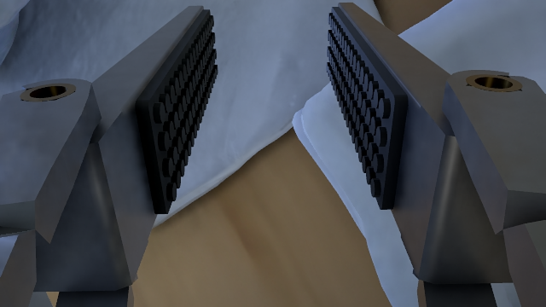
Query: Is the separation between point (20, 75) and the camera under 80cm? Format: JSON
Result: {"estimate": true}
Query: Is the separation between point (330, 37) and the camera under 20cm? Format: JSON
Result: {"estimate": true}
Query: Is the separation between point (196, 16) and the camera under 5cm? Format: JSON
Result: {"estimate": false}
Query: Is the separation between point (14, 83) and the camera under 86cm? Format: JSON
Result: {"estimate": true}
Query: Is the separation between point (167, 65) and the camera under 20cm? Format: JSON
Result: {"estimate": true}
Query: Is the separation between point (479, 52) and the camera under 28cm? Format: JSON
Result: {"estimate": true}
